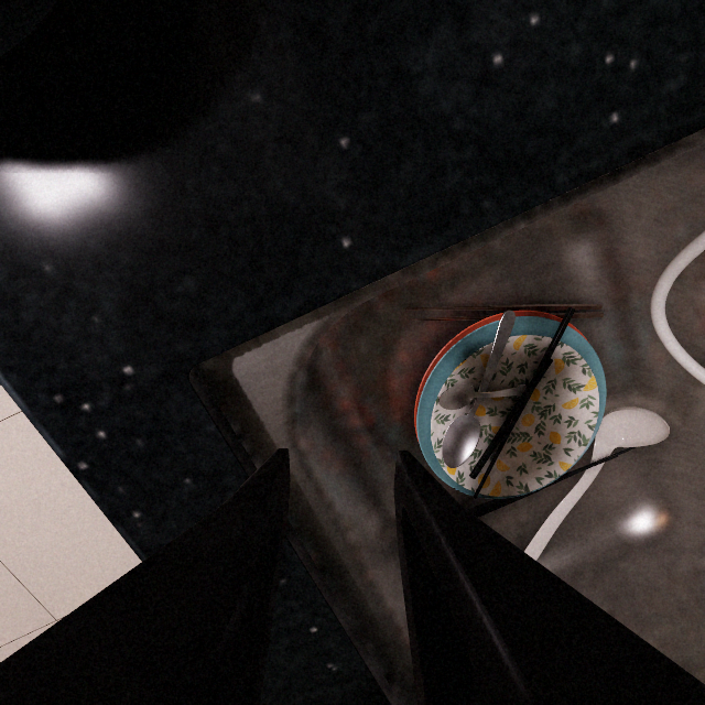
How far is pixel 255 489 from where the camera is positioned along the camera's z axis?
8.4 cm

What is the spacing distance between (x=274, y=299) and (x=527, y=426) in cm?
39.2

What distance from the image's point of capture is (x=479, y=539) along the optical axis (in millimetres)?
67

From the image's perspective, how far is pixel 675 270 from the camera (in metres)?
0.333

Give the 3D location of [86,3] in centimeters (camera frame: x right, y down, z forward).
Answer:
(-9.8, -12.9, 15.1)

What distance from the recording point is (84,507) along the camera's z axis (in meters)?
1.133

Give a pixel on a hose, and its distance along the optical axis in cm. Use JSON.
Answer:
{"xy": [680, 264], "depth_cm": 32.6}

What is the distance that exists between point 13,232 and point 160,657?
0.626ft

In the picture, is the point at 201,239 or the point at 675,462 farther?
the point at 675,462

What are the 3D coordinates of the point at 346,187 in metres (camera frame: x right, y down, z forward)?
(-0.003, -0.073, 0.180)

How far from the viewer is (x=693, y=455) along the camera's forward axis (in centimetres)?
46.6

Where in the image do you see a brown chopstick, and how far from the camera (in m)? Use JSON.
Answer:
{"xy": [546, 308], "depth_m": 0.456}

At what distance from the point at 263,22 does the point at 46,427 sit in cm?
20.0

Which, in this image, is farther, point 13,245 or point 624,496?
point 624,496

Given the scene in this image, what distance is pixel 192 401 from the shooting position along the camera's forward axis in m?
0.198

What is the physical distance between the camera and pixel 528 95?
0.180 metres

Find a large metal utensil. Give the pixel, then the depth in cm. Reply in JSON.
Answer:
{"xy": [463, 430], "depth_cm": 46.5}

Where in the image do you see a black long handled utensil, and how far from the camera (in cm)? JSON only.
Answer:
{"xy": [567, 313], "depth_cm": 42.7}

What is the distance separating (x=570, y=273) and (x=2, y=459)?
1357 mm

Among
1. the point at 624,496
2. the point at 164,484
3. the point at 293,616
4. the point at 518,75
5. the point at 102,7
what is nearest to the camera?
the point at 102,7

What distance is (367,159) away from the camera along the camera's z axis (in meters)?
0.178

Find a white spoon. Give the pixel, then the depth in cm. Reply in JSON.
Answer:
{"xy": [630, 434], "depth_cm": 50.9}
